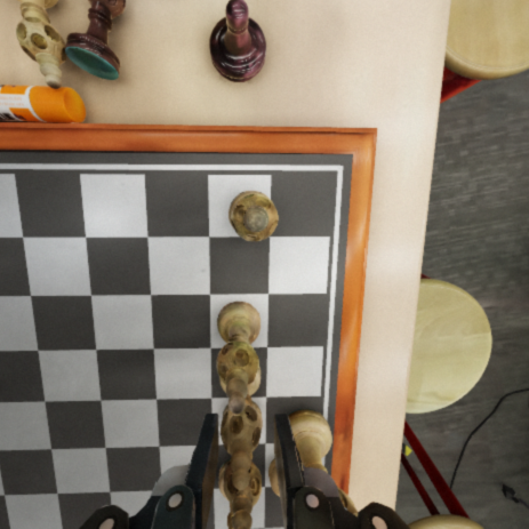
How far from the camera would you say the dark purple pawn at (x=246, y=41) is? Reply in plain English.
In this image, the depth of the dark purple pawn at (x=246, y=41) is roughly 138 millimeters.
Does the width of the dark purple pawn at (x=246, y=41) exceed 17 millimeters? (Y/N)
Y
